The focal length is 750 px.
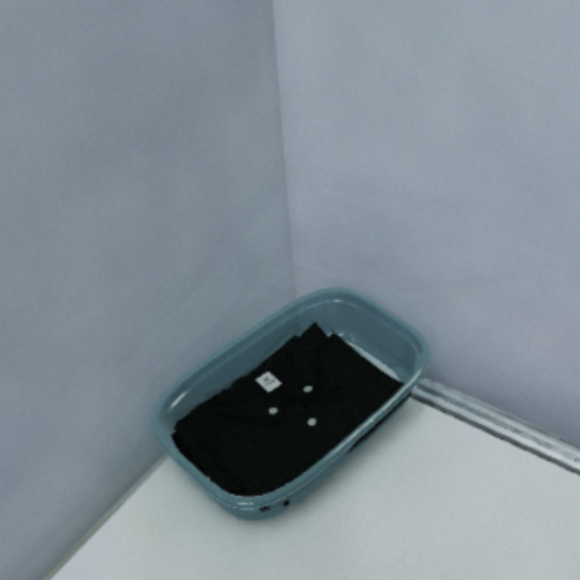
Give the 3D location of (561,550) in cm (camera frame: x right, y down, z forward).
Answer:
(32.0, 30.9, 87.5)

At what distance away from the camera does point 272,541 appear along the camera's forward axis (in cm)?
91.8

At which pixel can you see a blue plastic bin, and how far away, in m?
[388,333], 1.080 m

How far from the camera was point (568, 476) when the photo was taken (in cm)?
94.4

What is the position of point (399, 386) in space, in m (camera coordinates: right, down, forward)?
(0.148, 0.132, 1.000)

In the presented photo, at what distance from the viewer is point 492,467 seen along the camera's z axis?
963 millimetres

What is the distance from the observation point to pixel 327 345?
1096 mm

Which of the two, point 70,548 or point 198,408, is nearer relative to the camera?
point 70,548

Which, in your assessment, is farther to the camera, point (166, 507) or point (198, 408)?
point (198, 408)

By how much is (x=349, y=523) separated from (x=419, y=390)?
0.24 metres

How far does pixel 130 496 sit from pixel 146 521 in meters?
0.06

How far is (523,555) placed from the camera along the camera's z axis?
87.5cm

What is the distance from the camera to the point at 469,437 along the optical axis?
3.283 feet

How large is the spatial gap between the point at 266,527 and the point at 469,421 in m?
0.31

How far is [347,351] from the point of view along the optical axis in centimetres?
108.0

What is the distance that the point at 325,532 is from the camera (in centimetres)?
92.0

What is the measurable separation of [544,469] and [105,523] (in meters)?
0.54
